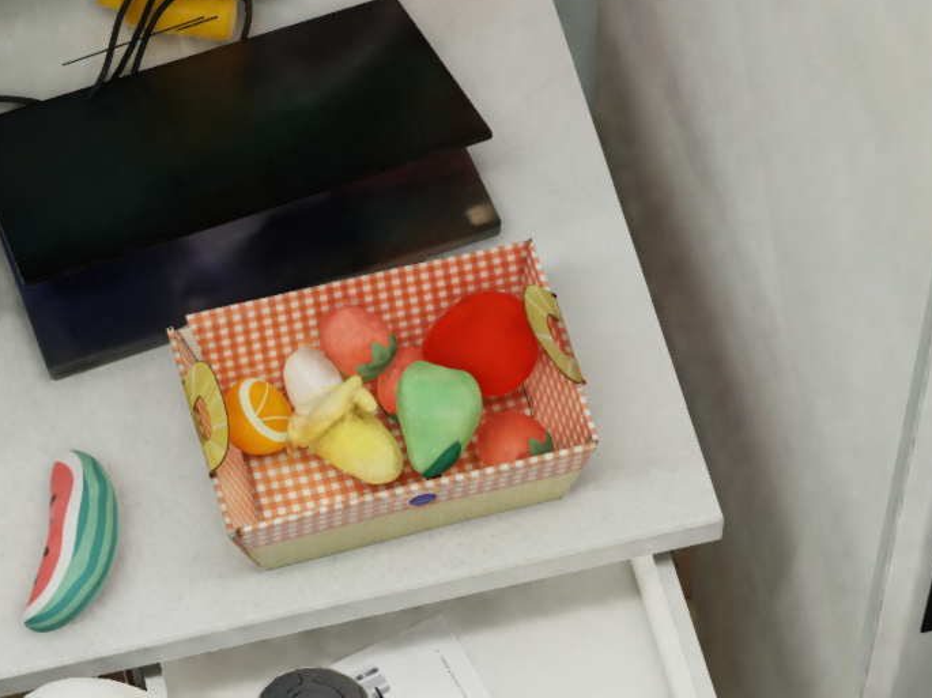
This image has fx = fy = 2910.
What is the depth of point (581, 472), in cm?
209.8
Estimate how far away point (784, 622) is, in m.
2.311
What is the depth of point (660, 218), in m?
2.448
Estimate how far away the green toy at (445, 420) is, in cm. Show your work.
Actual size: about 5.6 cm
Endpoints: (398, 420), (478, 420)
Apparent size = 478 - 398 = 80 px
Distance from the camera = focal length * actual size / apparent size = 2910 * 5.6 / 80 = 203.7 cm
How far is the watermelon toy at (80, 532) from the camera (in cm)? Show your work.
Actual size: about 12.5 cm
Endpoints: (62, 627), (95, 457)
Apparent size = sqrt((95 - 62)^2 + (627 - 457)^2) = 173 px
Distance from the camera = focal length * actual size / apparent size = 2910 * 12.5 / 173 = 210.3 cm
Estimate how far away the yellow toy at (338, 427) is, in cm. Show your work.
Actual size: about 6.5 cm
Endpoints: (327, 460), (358, 375)
Apparent size = sqrt((358 - 327)^2 + (460 - 375)^2) = 90 px
Distance from the camera = focal length * actual size / apparent size = 2910 * 6.5 / 90 = 210.2 cm
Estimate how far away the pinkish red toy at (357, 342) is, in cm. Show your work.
Actual size: about 5.6 cm
Endpoints: (328, 313), (385, 369)
Apparent size = sqrt((385 - 328)^2 + (369 - 313)^2) = 80 px
Distance from the camera = focal length * actual size / apparent size = 2910 * 5.6 / 80 = 203.7 cm
